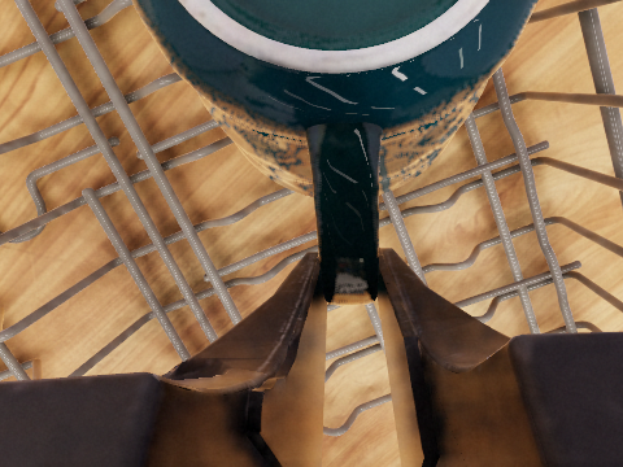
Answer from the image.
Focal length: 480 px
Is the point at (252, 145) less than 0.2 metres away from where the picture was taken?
Yep.
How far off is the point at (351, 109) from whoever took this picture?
0.087 metres.
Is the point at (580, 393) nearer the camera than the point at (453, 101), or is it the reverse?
The point at (580, 393).
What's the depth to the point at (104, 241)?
0.222 metres.
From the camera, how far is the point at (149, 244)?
0.216 metres.
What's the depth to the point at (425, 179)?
0.216 metres.
